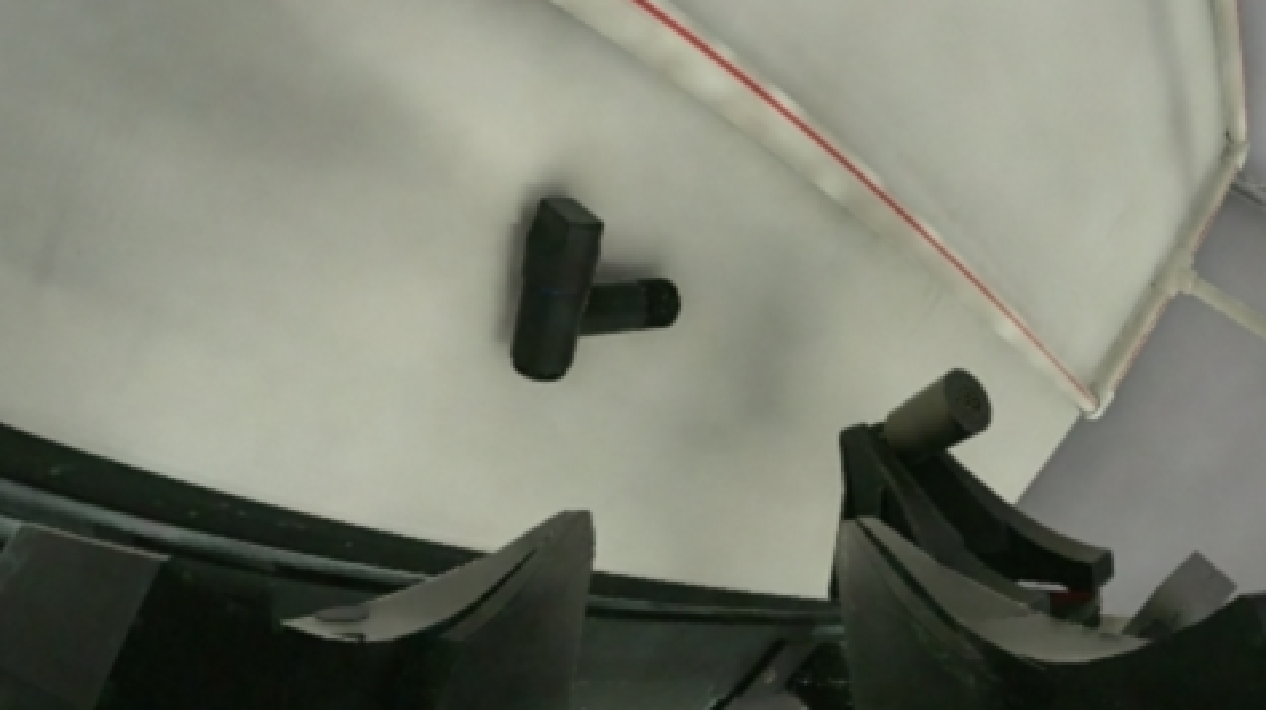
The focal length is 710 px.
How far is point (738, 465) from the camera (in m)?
0.40
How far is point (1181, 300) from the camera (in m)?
0.80
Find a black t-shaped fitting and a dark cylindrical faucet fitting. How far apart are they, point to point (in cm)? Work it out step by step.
Black t-shaped fitting: pixel (628, 305), depth: about 25.8 cm
Dark cylindrical faucet fitting: pixel (962, 393), depth: about 27.6 cm
Gap across the image: about 13.7 cm
Depth gap = 27.6 - 25.8 = 1.8 cm
Straight-line distance = sqrt(gap across the image^2 + depth gap^2) = sqrt(13.7^2 + 1.8^2) = 13.8 cm
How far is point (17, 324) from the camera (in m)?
0.14
